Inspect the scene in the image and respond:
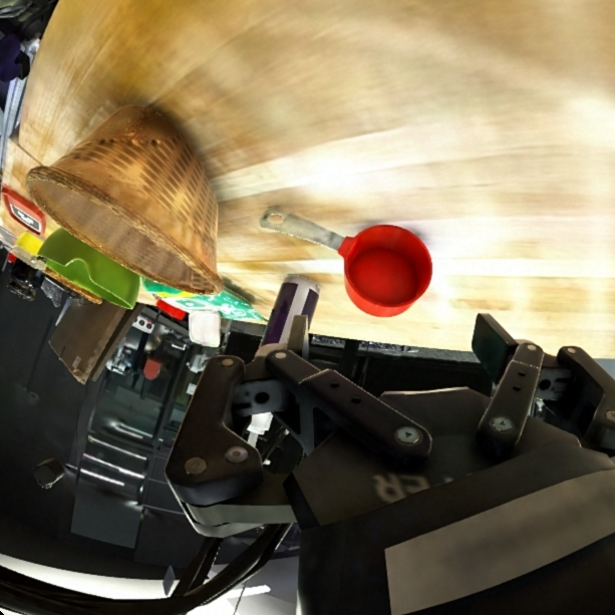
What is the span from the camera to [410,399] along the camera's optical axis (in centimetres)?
9.3

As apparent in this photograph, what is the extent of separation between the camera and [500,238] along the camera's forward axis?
0.19 m

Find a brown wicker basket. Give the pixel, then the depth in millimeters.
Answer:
[133,215], 143 millimeters

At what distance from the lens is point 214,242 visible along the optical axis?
253 millimetres

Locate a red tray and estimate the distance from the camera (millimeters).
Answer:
(33, 221), 526 millimeters

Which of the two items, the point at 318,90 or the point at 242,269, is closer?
the point at 318,90

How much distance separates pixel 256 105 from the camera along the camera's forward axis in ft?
0.49

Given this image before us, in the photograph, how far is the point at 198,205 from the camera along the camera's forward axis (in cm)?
21.1

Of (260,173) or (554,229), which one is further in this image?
(260,173)

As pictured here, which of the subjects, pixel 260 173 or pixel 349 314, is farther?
pixel 349 314

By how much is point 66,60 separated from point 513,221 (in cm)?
32.1

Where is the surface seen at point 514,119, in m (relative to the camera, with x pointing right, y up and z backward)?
(0.093, 0.083, -0.107)

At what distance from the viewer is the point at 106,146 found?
0.476ft

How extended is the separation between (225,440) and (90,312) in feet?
5.26

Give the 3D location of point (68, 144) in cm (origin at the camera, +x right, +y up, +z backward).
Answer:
(-24.1, 15.2, -23.0)

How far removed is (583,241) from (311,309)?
0.28m

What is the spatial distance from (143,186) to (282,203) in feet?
0.36

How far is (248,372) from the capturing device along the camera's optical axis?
11.4cm

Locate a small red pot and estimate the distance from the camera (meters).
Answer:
[400, 272], 0.242 meters

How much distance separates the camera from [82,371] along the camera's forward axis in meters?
1.01
